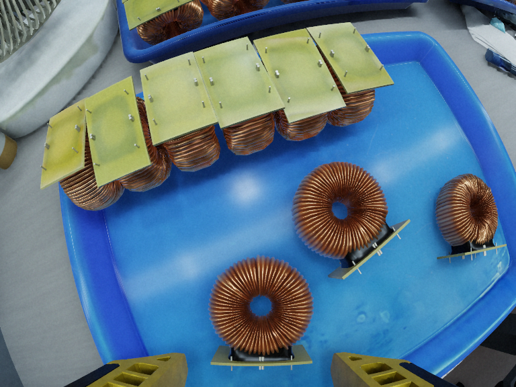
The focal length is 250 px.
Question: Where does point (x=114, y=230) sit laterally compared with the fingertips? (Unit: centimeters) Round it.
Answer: left by 10

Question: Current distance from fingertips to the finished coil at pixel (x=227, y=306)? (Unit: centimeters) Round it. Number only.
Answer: 3

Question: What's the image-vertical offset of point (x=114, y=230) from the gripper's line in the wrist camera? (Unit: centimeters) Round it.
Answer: up by 5

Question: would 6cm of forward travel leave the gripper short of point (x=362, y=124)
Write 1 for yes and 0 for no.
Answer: 1

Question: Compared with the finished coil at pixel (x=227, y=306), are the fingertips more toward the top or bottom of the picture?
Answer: bottom

